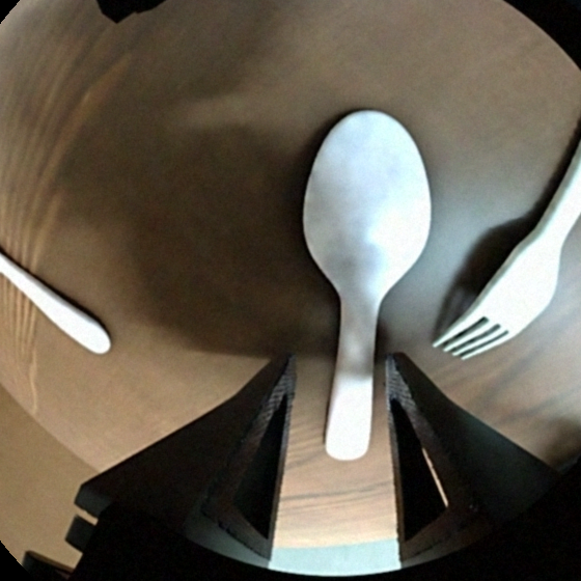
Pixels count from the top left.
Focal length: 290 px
Input: The spot at pixel column 170, row 98 — how far ahead of the fingertips along the approach axis in cm? Just the number.
Output: 0.8
Input: The spot at pixel column 188, row 98 — how far ahead of the fingertips along the approach axis in cm? Just the number.
Output: 0.8
Input: The spot at pixel column 98, row 255 — how far ahead of the fingertips along the approach axis in cm? Just the number.
Output: 0.9
Input: What left-right and up-down translation of the end effector aligns it with the spot at pixel column 98, row 255, leaving depth alone in cm?
Output: left by 10.0 / up by 4.0
Input: Up or down, and how much, to bring the fingers in line with the spot at pixel column 188, row 98 in the wrist camera picture in cm?
Output: up by 9.0
Input: How big a vertical shift, in the end effector's frame, aims the gripper at the spot at pixel column 170, row 98 in cm?
Output: up by 9.1
Input: If you want to line up with the spot at pixel column 170, row 98, is it a left or a right move?
Output: left
Input: The spot at pixel column 188, row 98 sideways from the fingers: how far in cm?
Output: left by 4.6
